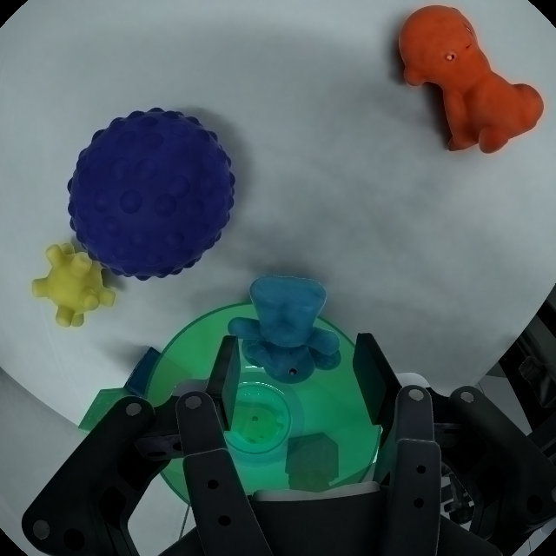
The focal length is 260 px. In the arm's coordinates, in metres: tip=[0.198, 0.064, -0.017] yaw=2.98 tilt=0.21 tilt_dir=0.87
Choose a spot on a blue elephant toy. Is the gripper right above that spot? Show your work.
Blue elephant toy: at (278, 302)
Where the gripper would land: (300, 311)
Offset right in the image ~ -0.012 m
Offset up in the image ~ 0.002 m
Image right, in the arm's axes = (cos(yaw), sin(yaw)) = (cos(2.98), sin(2.98)) = (-0.987, 0.161)
Image up, in the arm's axes = (-sin(yaw), cos(yaw)) = (-0.161, -0.987)
Move = offset right * image right + offset up * image up = -0.012 * (-0.987, 0.161) + 0.002 * (-0.161, -0.987) = (0.012, -0.004) m
Goal = tip + move = (0.198, 0.064) + (0.012, -0.004) = (0.210, 0.060) m
Length of the move = sqrt(0.012**2 + (-0.004)**2) = 0.013 m
Lined up (within 0.02 m)? 0.013 < 0.02, so yes
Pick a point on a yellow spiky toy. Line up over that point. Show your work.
Yellow spiky toy: at (86, 287)
Where the gripper would land: (300, 311)
Offset right in the image ~ -0.159 m
Offset up in the image ~ 0.001 m
Image right, in the arm's axes = (cos(yaw), sin(yaw)) = (cos(2.98), sin(2.98)) = (-0.987, 0.161)
Image up, in the arm's axes = (-sin(yaw), cos(yaw)) = (-0.161, -0.987)
Move = offset right * image right + offset up * image up = -0.159 * (-0.987, 0.161) + 0.001 * (-0.161, -0.987) = (0.157, -0.027) m
Goal = tip + move = (0.198, 0.064) + (0.157, -0.027) = (0.355, 0.037) m
Length of the move = sqrt(0.157**2 + (-0.027)**2) = 0.159 m
Lined up already (within 0.02 m)? 0.159 >= 0.02, so no
